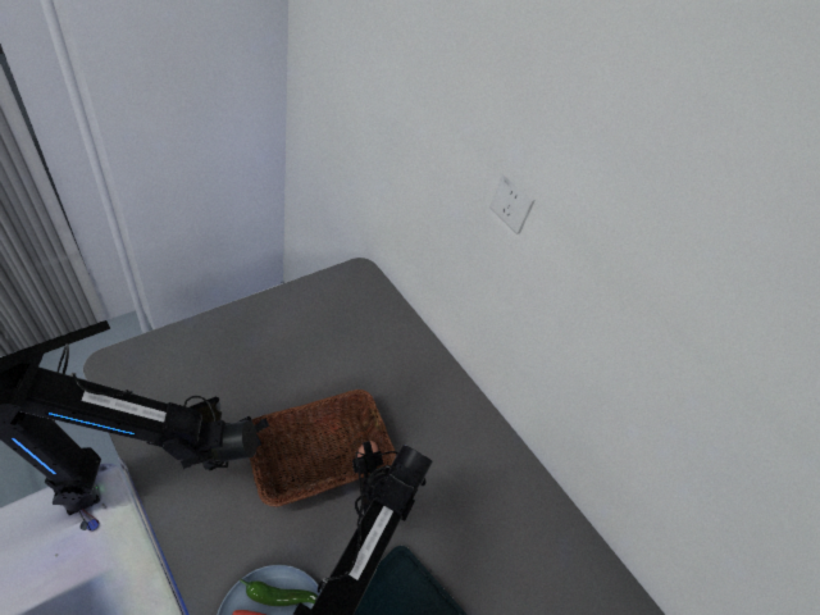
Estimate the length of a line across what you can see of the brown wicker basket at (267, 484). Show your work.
Physical span ≈ 28.9 cm
Opposite edges: (251, 467), (384, 423)
Apparent span = √((384 − 251)² + (467 − 423)²) = 140 px
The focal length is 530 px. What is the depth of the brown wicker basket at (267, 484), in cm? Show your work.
Depth = focal length × physical span ÷ apparent span = 530 × 28.9 ÷ 140 = 109.4 cm
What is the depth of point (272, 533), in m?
1.059
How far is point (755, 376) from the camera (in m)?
0.769
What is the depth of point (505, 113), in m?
0.981
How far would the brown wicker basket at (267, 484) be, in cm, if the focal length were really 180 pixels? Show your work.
Depth = focal length × physical span ÷ apparent span = 180 × 28.9 ÷ 140 = 37.2 cm
